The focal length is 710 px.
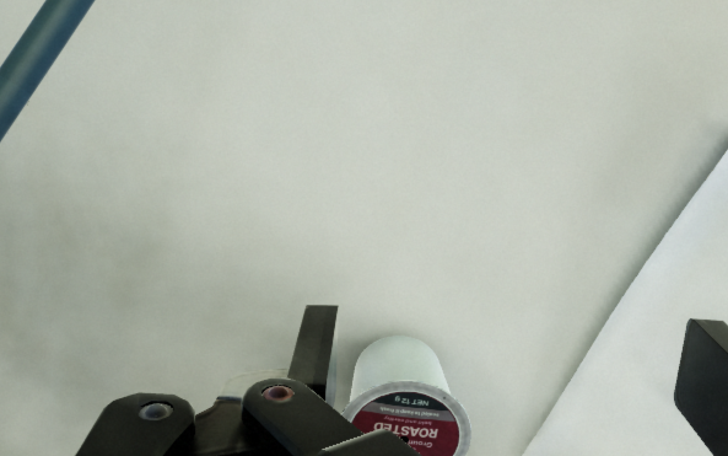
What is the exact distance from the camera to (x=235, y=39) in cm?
25.2

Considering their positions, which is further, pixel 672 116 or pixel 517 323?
pixel 517 323

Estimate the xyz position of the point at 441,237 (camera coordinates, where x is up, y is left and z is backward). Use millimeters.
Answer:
(-4, -31, -282)

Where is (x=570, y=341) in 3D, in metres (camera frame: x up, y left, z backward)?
(-0.048, -0.088, -0.302)

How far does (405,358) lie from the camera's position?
279 millimetres

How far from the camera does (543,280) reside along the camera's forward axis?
0.290 meters

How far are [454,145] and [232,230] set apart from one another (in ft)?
0.302

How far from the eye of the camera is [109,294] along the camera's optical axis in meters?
0.291

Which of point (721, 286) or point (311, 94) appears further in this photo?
point (721, 286)

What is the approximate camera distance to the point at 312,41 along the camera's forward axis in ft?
0.829

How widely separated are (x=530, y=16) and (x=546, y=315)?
0.396ft

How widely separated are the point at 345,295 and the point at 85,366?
11.7 centimetres

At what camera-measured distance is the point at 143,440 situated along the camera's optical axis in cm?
10.0

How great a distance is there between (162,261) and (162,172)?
0.037 m

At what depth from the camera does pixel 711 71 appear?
258 mm

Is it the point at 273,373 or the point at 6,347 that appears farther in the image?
the point at 6,347

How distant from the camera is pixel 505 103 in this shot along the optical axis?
0.860ft
